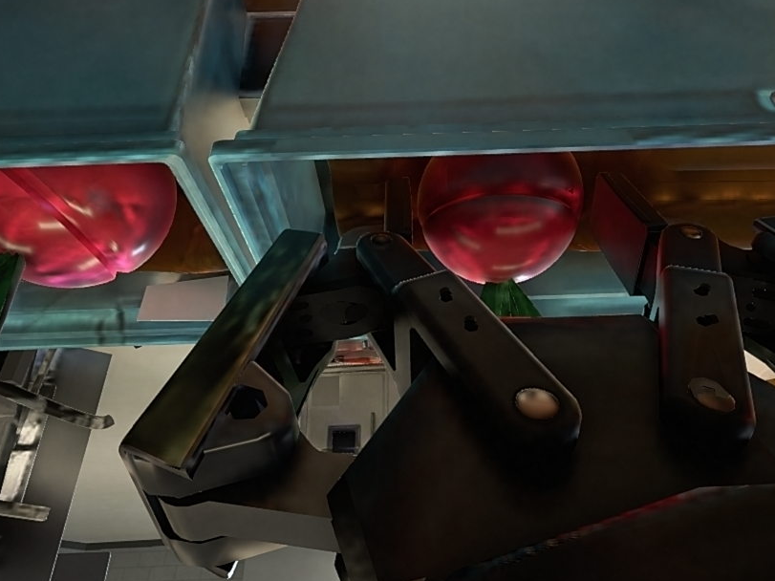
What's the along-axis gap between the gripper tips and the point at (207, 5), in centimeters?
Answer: ~1.5 centimeters
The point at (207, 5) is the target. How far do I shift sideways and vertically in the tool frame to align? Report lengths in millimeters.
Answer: left: 89 millimeters / up: 57 millimeters
